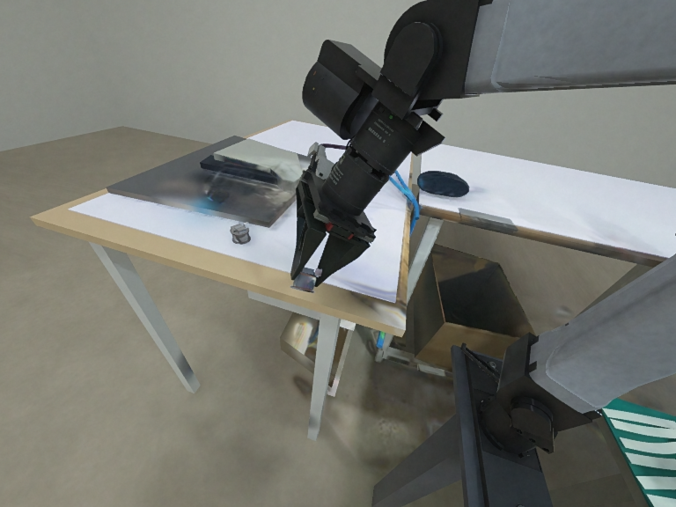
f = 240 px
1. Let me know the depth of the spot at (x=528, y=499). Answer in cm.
28.0
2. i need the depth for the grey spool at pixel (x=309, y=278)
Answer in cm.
29.1
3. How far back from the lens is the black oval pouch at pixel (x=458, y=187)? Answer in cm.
63.7
